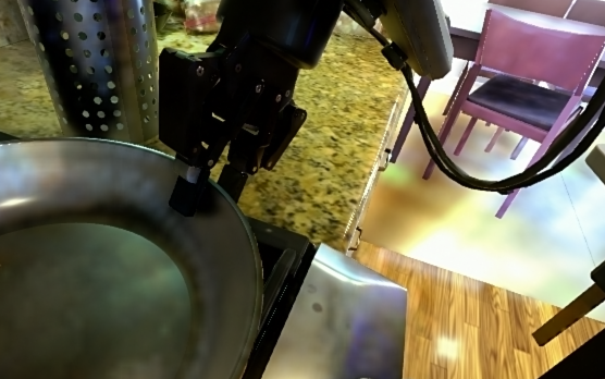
The depth of the dining chair @ column 544, row 121 is 1769 mm.
From the lens, point column 504, row 342 is about 1368 mm away.
The actual distance between point column 499, row 122 and the dining chair @ column 544, row 121 is close to 169 mm.
Point column 504, row 342 lies at a distance from point column 42, row 162 of about 1562 mm.
Point column 251, row 364 appears at a camera distance of 222 mm.
Between point column 82, row 309 and point column 550, row 31, the nearer to the camera turns out to be point column 82, row 309.
